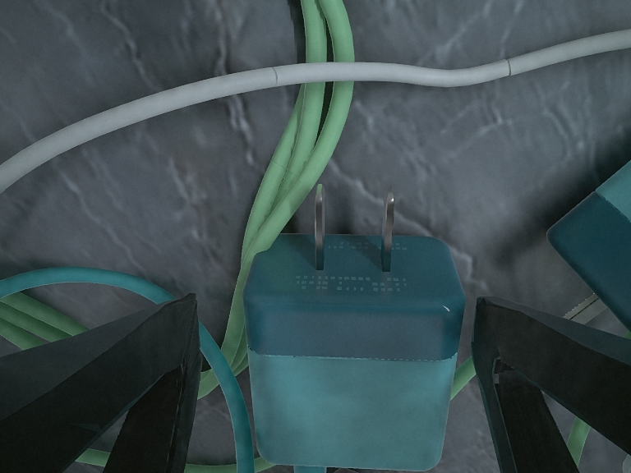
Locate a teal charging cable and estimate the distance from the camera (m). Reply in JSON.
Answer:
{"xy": [65, 273], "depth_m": 0.116}

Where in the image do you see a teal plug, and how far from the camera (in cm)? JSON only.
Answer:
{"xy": [334, 335], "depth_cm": 9.3}

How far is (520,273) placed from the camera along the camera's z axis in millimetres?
119

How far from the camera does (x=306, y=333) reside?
93 millimetres

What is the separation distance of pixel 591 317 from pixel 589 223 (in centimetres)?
2.1

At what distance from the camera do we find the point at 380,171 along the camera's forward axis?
4.21 inches

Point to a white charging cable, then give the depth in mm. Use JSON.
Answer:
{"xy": [439, 77], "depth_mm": 94}

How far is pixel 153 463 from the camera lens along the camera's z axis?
0.081 metres

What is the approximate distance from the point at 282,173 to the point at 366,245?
0.074 feet

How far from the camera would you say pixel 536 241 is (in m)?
0.115

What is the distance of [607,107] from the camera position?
10.1cm

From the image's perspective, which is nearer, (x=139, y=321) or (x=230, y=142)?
(x=139, y=321)

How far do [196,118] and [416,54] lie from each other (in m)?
0.044

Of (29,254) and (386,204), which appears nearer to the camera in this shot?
(386,204)

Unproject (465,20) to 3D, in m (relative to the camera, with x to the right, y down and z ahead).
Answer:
(0.027, -0.039, 0.093)

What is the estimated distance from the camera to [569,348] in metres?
0.063

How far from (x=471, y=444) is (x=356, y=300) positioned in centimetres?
8.2

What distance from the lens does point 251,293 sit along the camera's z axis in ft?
0.304

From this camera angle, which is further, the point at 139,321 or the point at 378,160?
the point at 378,160

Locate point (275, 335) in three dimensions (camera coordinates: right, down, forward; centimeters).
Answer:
(-0.7, 1.8, 9.4)
